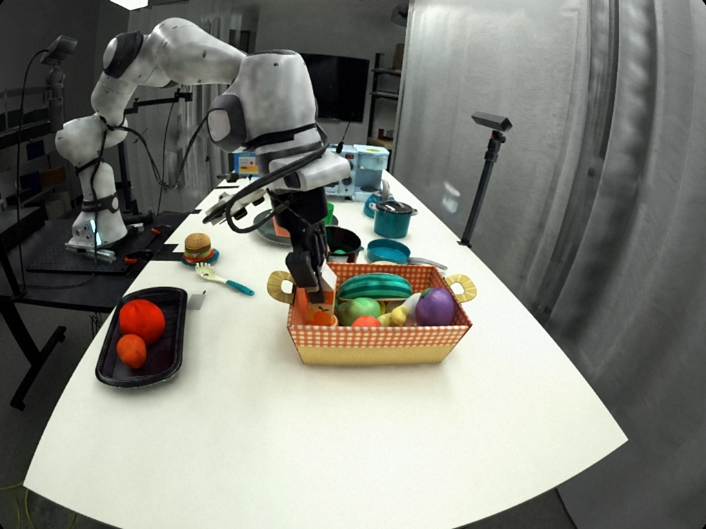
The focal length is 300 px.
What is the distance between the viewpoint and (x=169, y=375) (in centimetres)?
35.2

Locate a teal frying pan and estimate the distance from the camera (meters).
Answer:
(378,252), 0.793 meters

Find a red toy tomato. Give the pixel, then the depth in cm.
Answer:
(143, 324), 38.9 cm

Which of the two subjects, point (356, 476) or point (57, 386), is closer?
point (356, 476)

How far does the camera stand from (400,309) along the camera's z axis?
1.490ft

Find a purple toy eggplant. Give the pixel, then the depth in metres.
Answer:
[430, 310], 0.421 metres

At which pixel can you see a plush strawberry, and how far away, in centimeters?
[135, 352], 35.4 centimeters

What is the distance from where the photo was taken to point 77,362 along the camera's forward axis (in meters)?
1.100

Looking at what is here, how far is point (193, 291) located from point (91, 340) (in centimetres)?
143.5

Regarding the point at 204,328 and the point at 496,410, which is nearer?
the point at 496,410

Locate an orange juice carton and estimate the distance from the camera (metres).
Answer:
[320,316], 0.465 metres

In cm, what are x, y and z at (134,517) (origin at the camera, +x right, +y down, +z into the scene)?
(-24.2, 28.1, 18.5)

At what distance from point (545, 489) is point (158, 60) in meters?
0.907

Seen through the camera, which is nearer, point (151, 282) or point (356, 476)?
point (356, 476)

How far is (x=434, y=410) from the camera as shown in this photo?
38.2cm

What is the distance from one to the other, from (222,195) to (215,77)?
0.918ft

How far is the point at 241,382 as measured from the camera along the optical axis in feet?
1.298

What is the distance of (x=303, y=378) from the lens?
0.419 meters

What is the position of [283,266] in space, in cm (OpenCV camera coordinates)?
(-16.3, 0.6, 69.3)

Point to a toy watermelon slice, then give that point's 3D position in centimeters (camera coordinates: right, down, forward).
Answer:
(390,290), at (6.3, 4.3, 49.9)

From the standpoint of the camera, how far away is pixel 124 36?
352 mm

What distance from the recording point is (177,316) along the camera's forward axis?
0.490 metres

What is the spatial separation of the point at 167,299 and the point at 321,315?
326mm
